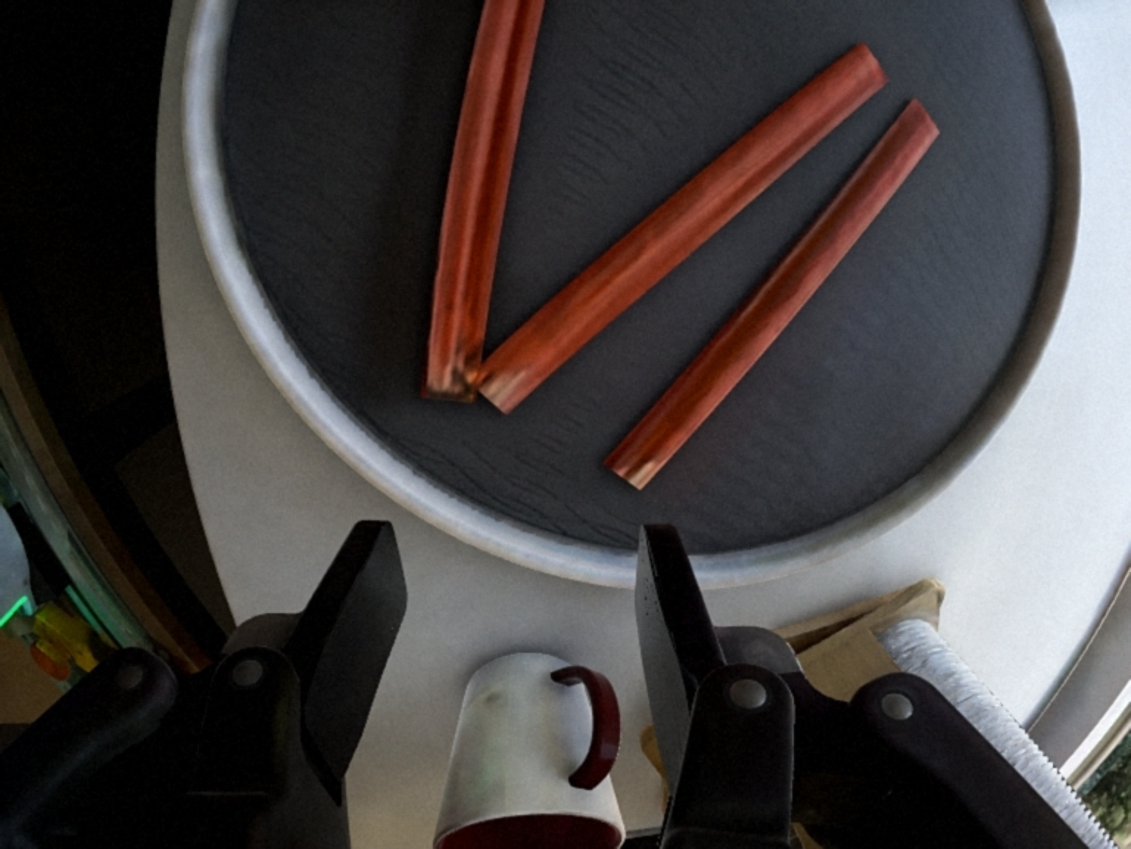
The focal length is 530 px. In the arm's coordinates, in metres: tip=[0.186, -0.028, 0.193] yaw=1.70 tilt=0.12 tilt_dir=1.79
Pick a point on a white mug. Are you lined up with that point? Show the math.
White mug: at (555, 780)
Where the gripper would land: (507, 396)
Gap right in the picture ≈ 0.010 m
Gap up in the picture ≈ -0.151 m
Picture right, in the arm's axes = (cos(yaw), sin(yaw)) = (cos(1.70), sin(1.70)) = (-0.129, 0.992)
Picture up, in the arm's axes = (-sin(yaw), cos(yaw)) = (-0.992, -0.129)
Move = gap right * picture right + gap up * picture up = 0.010 * (-0.129, 0.992) + (-0.151) * (-0.992, -0.129) = (0.149, 0.029) m
Target = tip + move = (0.186, -0.028) + (0.149, 0.029) = (0.335, 0.001) m
Distance to move = sqrt(0.149^2 + 0.029^2) = 0.152 m
Lined up (within 0.02 m)? 0.152 >= 0.02, so no
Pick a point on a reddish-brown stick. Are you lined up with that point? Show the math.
Reddish-brown stick: at (489, 164)
Where the gripper would land: (507, 396)
Gap right in the picture ≈ -0.004 m
Gap up in the picture ≈ 0.084 m
Picture right, in the arm's axes = (cos(yaw), sin(yaw)) = (cos(1.70), sin(1.70)) = (-0.129, 0.992)
Picture up, in the arm's axes = (-sin(yaw), cos(yaw)) = (-0.992, -0.129)
Move = gap right * picture right + gap up * picture up = -0.004 * (-0.129, 0.992) + 0.084 * (-0.992, -0.129) = (-0.083, -0.015) m
Target = tip + move = (0.186, -0.028) + (-0.083, -0.015) = (0.103, -0.043) m
Distance to move = sqrt((-0.083)^2 + (-0.015)^2) = 0.084 m
Lined up (within 0.02 m)? 0.084 >= 0.02, so no
